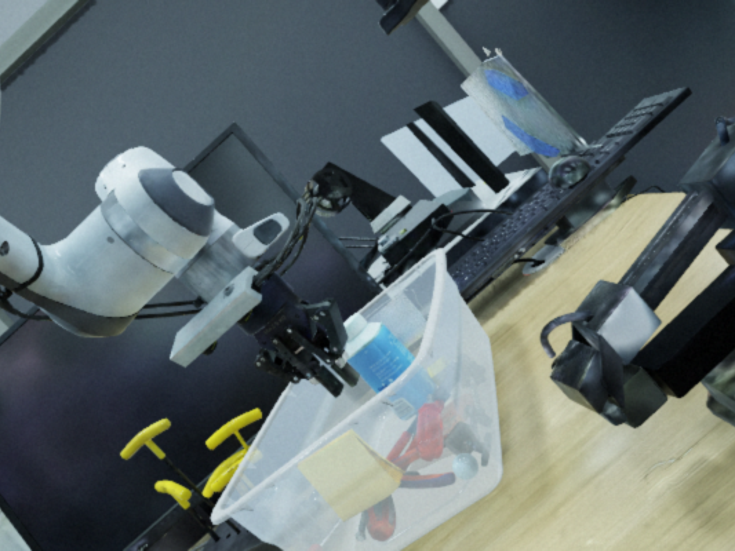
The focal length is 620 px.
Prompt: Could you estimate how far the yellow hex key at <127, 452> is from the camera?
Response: around 799 mm

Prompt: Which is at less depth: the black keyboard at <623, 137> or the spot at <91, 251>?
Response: the spot at <91, 251>

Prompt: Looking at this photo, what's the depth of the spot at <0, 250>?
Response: around 501 mm

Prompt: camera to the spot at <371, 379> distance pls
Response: around 809 mm

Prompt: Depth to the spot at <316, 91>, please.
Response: around 2242 mm

